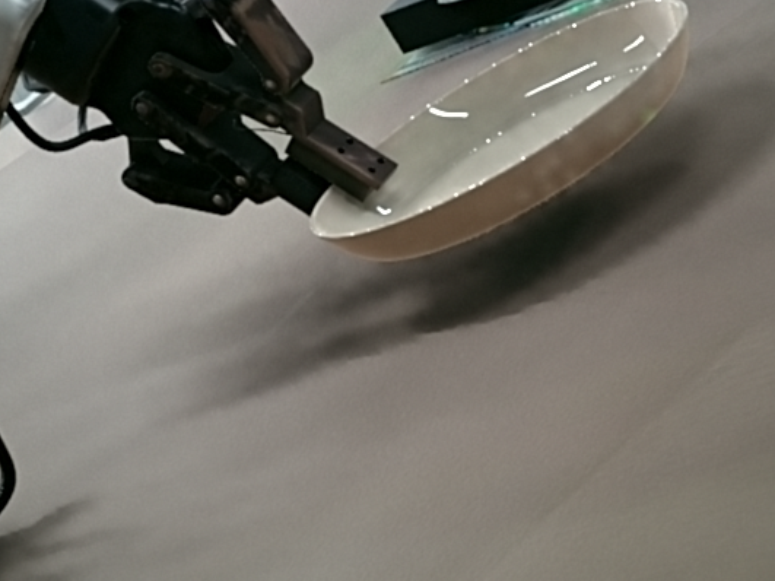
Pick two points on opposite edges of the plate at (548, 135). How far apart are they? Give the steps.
Actual size ≈ 18.2 cm
Opposite edges: (332, 245), (688, 31)
Size in the image = √((688 - 332)² + (245 - 31)²) = 415 px
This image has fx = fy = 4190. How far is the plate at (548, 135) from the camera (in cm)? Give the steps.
Depth = focal length × actual size / size in the image = 4190 × 18.2 / 415 = 183.8 cm
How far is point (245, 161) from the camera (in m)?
1.948
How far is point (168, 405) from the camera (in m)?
1.995
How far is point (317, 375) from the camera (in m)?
1.895
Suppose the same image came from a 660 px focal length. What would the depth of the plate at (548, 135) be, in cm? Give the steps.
Depth = focal length × actual size / size in the image = 660 × 18.2 / 415 = 28.9 cm
